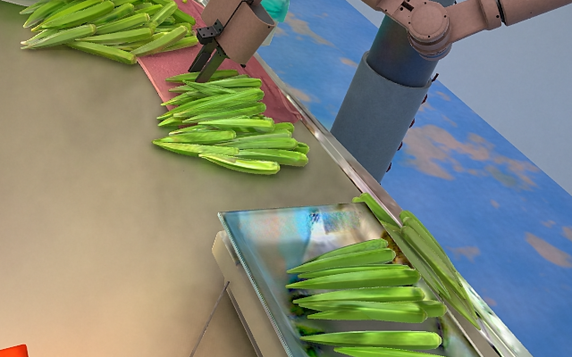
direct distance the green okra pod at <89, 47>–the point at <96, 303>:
24.2 inches
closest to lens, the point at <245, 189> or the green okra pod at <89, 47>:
The point at <245, 189>
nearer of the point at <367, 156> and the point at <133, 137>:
The point at <133, 137>
